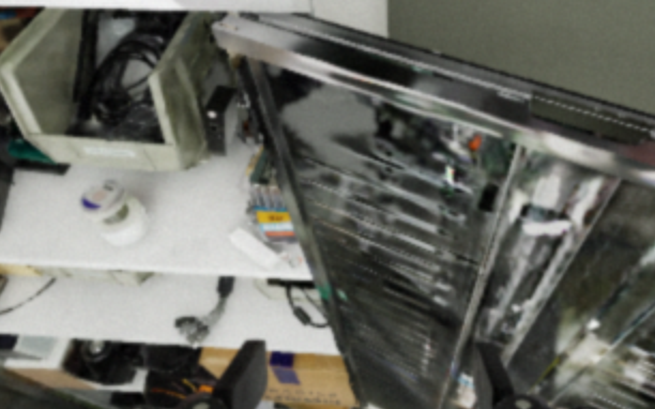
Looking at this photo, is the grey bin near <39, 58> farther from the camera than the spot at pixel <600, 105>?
Yes
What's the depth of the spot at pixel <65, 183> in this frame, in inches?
Around 29.4in
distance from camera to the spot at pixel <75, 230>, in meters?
Around 0.696m
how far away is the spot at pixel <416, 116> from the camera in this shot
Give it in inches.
Around 9.7in
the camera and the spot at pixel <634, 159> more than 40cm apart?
No
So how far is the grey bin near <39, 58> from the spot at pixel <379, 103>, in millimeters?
Around 579mm
